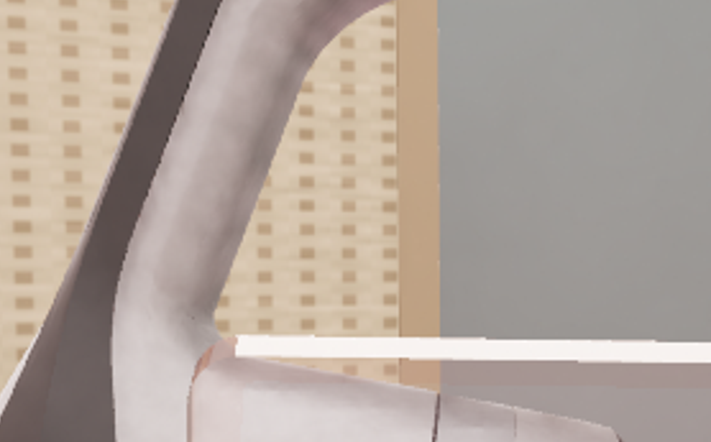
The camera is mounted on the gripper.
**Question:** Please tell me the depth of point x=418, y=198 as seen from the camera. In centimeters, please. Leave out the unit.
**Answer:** 137

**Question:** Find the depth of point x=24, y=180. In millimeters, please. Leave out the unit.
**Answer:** 1220

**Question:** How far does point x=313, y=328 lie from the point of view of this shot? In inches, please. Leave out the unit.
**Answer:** 52

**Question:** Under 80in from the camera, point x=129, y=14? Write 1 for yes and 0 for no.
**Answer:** 1

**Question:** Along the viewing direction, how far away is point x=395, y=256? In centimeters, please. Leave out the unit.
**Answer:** 136

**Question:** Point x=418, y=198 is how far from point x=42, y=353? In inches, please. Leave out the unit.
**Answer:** 37

